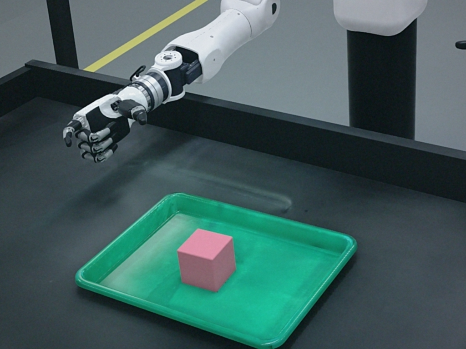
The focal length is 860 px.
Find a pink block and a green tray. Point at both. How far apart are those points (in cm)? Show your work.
Pink block: at (210, 272), depth ≈ 120.5 cm
Green tray: at (302, 255), depth ≈ 127.6 cm
Offset across the image ≈ 13.5 cm
Depth offset = 127.6 - 120.5 = 7.1 cm
Total distance = √(offset across the image² + depth offset²) = √(13.5² + 7.1²) = 15.3 cm
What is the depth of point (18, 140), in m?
1.691
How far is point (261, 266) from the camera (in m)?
1.263
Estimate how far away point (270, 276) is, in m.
1.239
